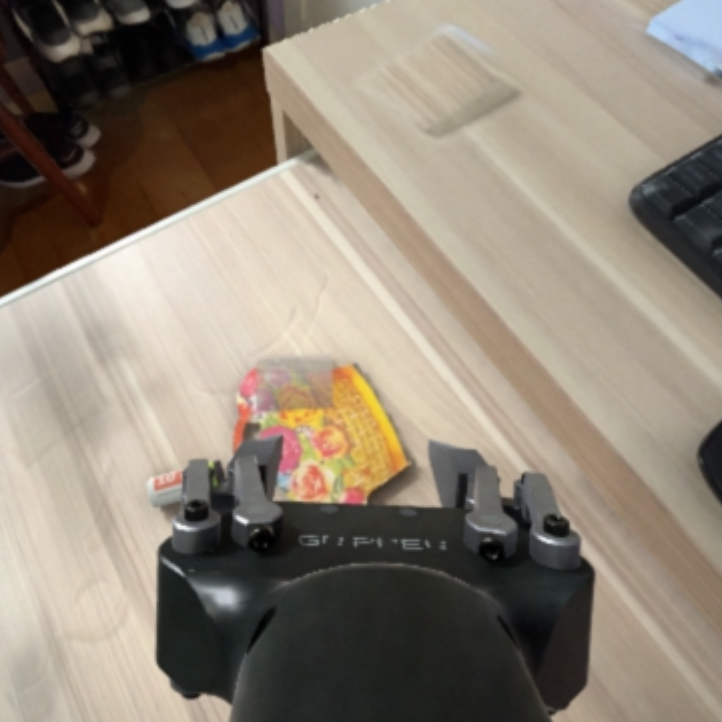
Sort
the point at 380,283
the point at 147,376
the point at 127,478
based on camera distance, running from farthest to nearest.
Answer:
the point at 380,283 > the point at 147,376 > the point at 127,478

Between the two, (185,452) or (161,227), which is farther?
(161,227)

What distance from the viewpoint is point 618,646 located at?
287 mm

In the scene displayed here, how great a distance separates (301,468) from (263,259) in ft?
0.477

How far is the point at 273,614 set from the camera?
0.307 ft

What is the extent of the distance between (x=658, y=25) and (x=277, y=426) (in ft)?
1.181

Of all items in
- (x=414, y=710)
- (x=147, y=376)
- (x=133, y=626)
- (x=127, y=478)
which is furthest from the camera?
(x=147, y=376)

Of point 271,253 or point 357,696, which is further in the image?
point 271,253

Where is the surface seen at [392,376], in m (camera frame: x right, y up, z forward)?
(0.018, -0.008, 0.334)

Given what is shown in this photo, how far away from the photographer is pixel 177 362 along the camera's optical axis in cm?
32.8

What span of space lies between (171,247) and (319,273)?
0.107 metres

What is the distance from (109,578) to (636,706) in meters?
0.265

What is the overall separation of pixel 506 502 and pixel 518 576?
0.177 feet

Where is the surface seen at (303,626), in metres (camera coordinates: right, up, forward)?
(-0.009, -0.038, 0.081)

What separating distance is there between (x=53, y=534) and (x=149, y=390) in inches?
3.53

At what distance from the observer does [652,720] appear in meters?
0.277

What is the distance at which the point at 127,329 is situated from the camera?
0.334m

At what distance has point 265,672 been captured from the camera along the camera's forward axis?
0.078 m

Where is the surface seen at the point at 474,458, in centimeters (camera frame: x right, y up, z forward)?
(3.8, -3.2, 19.1)

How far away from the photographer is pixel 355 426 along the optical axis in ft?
1.031

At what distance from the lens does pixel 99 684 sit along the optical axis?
265 mm

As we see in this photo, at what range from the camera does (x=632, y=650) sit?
0.942 ft

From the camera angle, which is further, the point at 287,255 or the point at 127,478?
the point at 287,255
